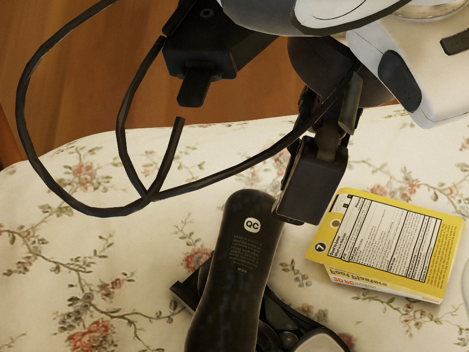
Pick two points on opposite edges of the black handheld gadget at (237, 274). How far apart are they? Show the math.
True size ≈ 4.6 cm
Opposite edges: (209, 268), (266, 281)
Size in pixels = sqrt((266 - 209)^2 + (281 - 268)^2) = 58 px
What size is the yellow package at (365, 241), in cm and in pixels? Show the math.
True size ≈ 11.1 cm
Opposite edges: (318, 228), (453, 265)
Size in pixels = sqrt((453 - 318)^2 + (265 - 228)^2) = 140 px
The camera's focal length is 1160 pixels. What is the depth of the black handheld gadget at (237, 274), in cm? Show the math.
Distance = focal length * true size / size in pixels = 1160 * 4.6 / 58 = 92.0 cm
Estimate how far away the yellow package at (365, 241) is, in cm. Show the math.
Distance = focal length * true size / size in pixels = 1160 * 11.1 / 140 = 92.0 cm
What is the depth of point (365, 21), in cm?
51.9
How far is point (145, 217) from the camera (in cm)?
98.5
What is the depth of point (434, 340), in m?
0.898
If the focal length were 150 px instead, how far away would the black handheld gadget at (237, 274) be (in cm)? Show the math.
Distance = focal length * true size / size in pixels = 150 * 4.6 / 58 = 11.9 cm
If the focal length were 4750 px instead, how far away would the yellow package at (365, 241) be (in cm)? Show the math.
Distance = focal length * true size / size in pixels = 4750 * 11.1 / 140 = 376.6 cm
